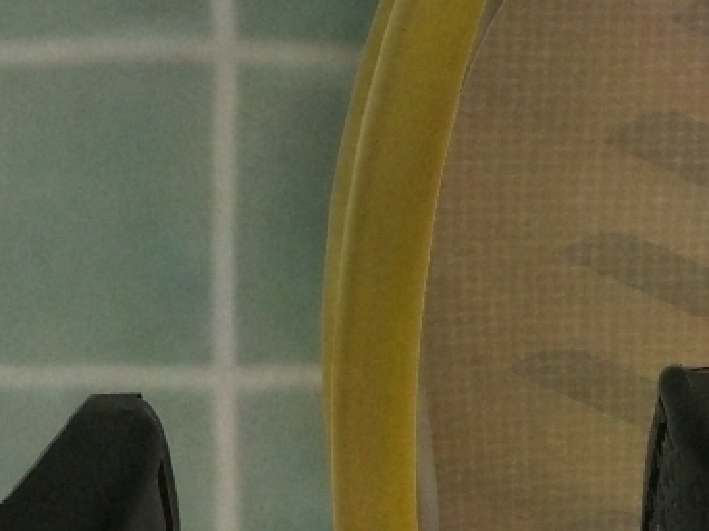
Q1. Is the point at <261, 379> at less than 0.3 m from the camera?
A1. Yes.

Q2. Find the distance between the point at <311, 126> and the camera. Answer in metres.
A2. 0.204 m.

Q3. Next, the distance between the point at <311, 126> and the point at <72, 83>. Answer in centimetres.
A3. 2.9 cm.

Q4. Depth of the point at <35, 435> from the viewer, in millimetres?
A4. 204 mm.

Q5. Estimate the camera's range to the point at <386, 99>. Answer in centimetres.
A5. 13.6 cm.

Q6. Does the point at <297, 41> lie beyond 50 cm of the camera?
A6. No.

